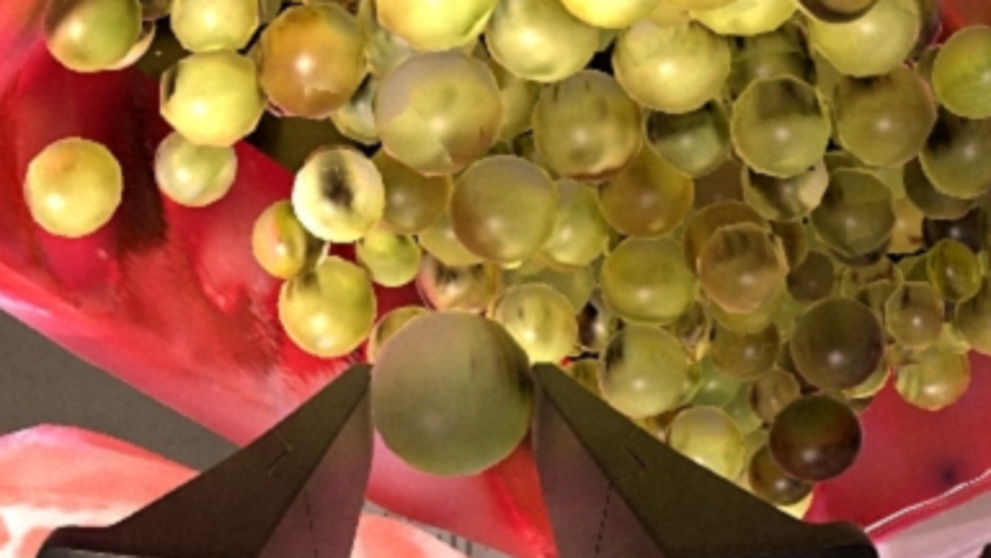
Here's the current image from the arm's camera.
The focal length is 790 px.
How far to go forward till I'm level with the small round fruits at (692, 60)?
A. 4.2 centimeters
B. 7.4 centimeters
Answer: B.
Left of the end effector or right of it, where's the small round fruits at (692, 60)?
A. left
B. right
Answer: B.
